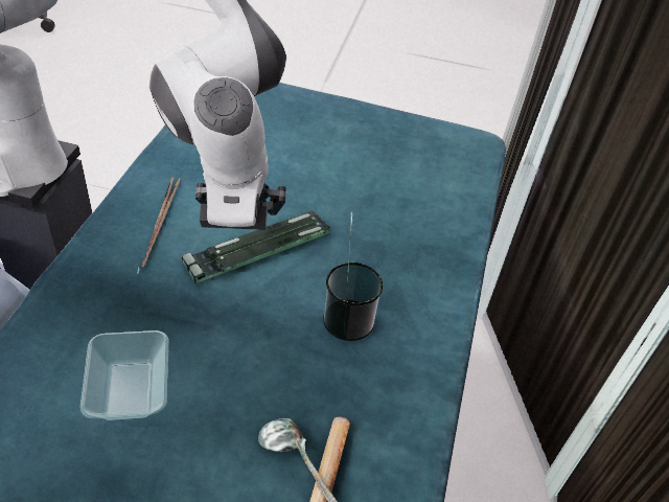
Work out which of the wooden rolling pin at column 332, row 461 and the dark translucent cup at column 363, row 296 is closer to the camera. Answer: the wooden rolling pin
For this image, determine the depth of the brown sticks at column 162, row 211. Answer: about 131.5 centimeters
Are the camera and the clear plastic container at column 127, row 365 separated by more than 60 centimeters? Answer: yes
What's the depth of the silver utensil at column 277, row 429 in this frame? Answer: about 98.6 centimeters
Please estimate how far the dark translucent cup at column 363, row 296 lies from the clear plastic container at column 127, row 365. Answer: about 39.1 centimeters
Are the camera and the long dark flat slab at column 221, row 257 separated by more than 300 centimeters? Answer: no
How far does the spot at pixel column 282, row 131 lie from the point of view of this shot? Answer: about 152.8 centimeters
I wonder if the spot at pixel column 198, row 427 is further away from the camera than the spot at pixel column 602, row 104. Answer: no
